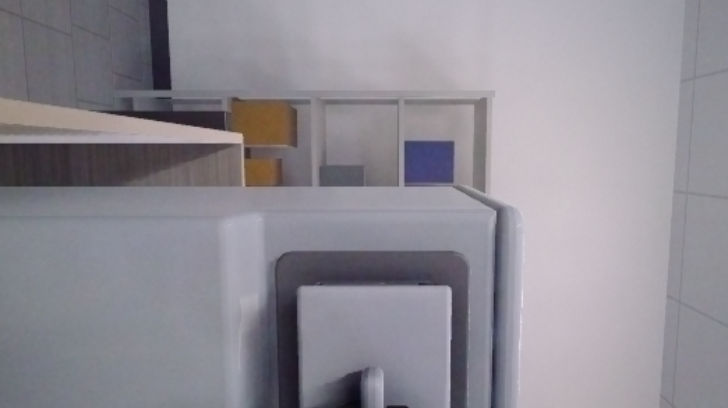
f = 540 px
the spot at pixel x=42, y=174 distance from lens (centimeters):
56.2
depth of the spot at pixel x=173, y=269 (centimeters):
17.6
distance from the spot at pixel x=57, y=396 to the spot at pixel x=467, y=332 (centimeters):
14.0
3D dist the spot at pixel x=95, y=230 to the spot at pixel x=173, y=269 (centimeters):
2.7
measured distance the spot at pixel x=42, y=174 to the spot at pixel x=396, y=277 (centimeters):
50.4
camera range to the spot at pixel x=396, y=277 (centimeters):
18.8
